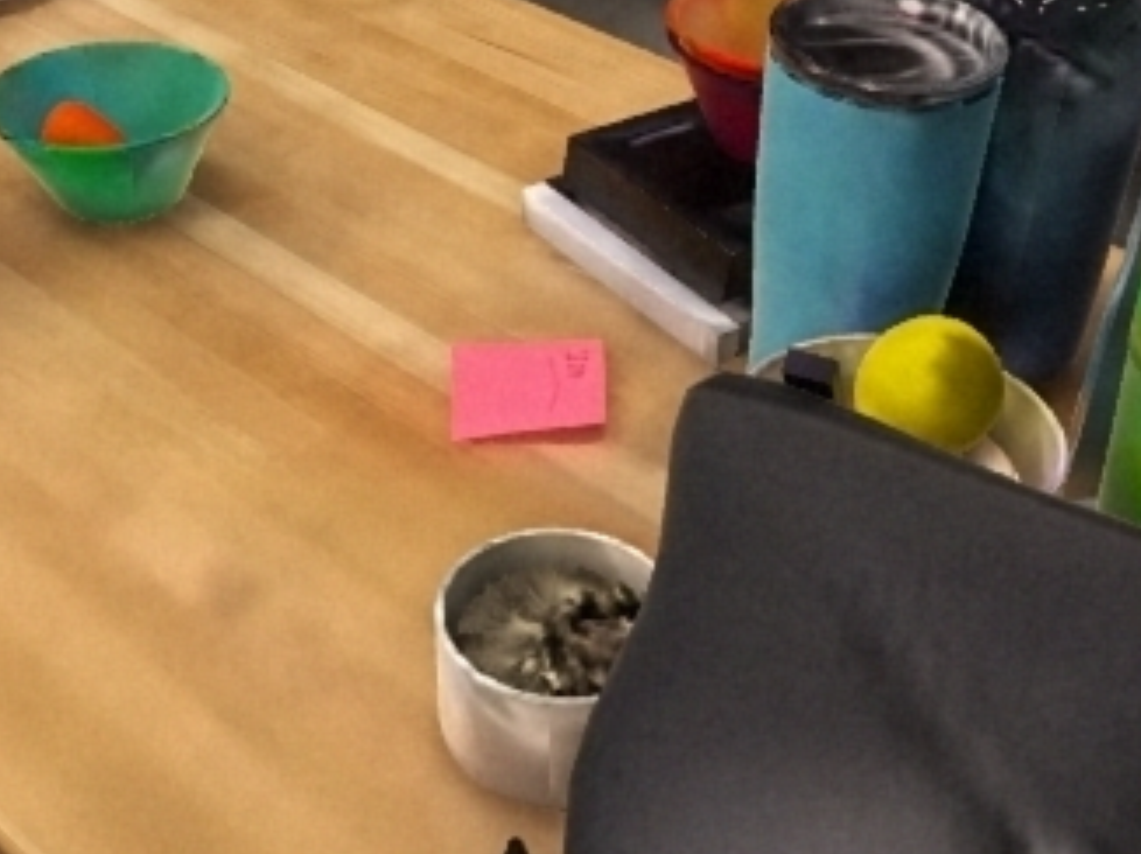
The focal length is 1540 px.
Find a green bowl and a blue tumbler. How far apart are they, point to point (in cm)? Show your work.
Green bowl: at (173, 99), depth ≈ 80.8 cm
Blue tumbler: at (859, 61), depth ≈ 55.0 cm
Offset across the image ≈ 32.0 cm
Depth offset = 80.8 − 55.0 = 25.8 cm
Straight-line distance = √(offset across the image² + depth offset²) = √(32.0² + 25.8²) = 41.1 cm
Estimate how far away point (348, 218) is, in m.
0.790
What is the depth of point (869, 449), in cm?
38.5
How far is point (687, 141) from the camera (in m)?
0.759
